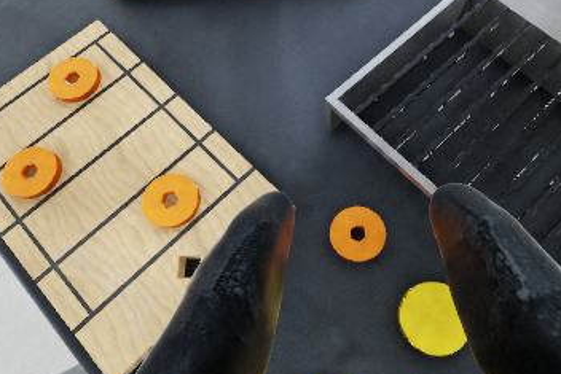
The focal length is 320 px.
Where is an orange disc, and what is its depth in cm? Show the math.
Pixel: (351, 214)
Edge pixels: (329, 234), (385, 234)
Span in the image = 385 - 329 = 56 px
Actual span ≈ 2.6 cm
Depth = focal length · actual span / span in the image = 320 · 2.6 / 56 = 14.9 cm
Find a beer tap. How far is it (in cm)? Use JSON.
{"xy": [510, 7], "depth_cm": 15.5}
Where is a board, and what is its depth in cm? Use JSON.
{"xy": [58, 242], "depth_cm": 14.5}
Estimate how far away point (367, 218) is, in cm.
14.9
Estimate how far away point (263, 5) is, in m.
0.191
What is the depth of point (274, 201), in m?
0.092
